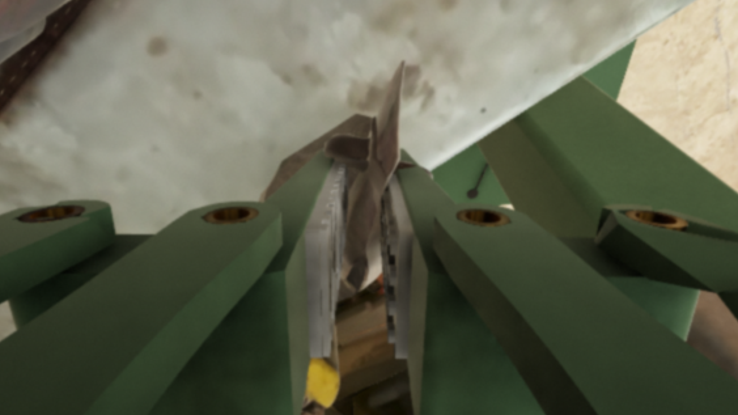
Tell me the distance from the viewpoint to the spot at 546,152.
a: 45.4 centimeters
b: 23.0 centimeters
a
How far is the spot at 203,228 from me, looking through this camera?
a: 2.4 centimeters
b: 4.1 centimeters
b
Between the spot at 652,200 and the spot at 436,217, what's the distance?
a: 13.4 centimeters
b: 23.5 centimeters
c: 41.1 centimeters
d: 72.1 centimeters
c
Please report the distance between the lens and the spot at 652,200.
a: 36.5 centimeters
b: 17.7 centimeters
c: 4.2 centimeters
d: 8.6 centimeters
a
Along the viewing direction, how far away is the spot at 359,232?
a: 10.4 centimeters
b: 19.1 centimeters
a
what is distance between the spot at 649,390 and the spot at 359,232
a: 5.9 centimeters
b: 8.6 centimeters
b
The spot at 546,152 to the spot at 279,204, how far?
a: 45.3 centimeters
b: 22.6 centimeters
a
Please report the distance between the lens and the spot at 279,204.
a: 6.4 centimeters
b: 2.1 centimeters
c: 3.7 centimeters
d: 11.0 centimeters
a
